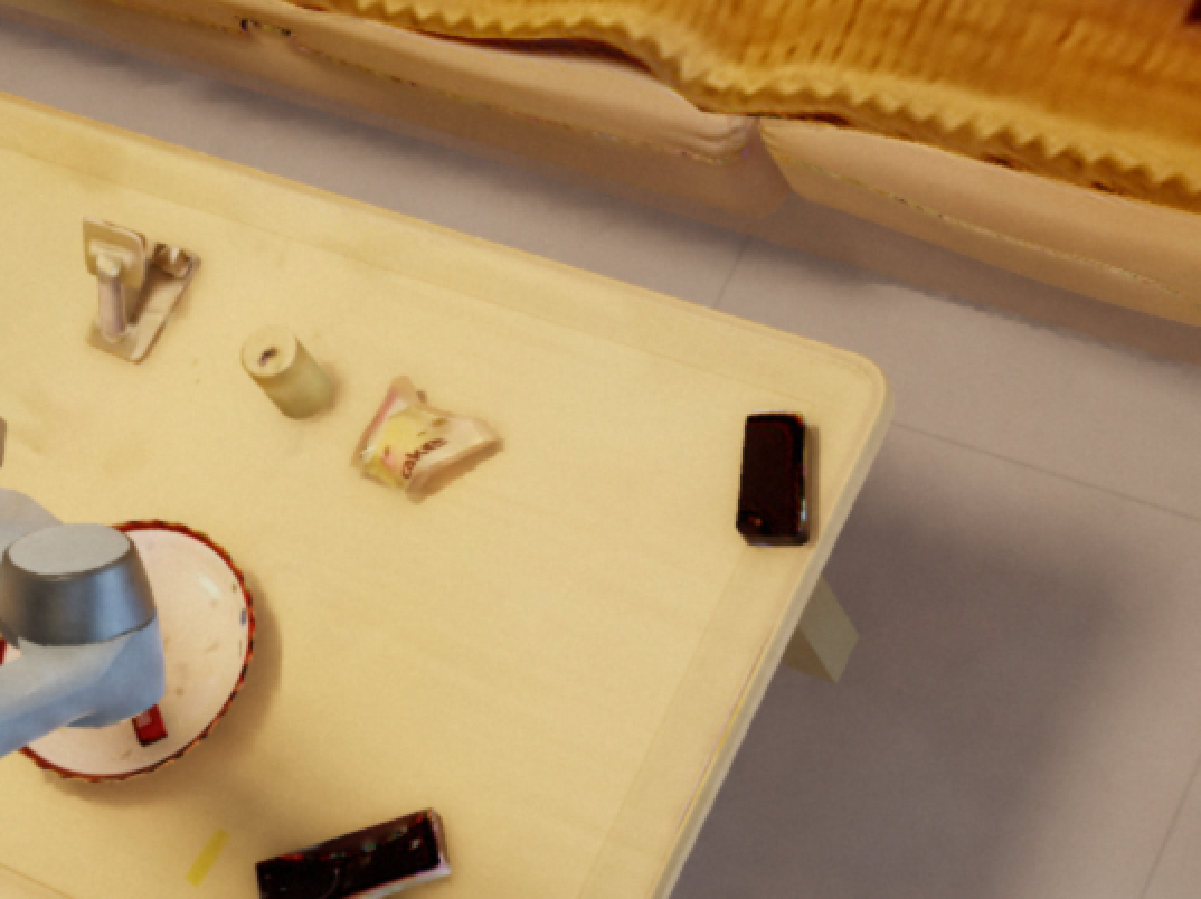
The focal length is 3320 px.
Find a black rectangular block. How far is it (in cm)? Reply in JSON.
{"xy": [786, 457], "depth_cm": 259.4}
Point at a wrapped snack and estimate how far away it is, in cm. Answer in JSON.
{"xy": [408, 455], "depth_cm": 269.7}
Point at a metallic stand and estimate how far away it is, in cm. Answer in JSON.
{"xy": [148, 280], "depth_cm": 291.8}
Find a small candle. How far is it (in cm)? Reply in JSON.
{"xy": [273, 345], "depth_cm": 274.9}
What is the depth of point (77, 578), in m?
2.108
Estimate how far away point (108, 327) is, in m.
2.886
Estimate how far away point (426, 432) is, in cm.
270.3
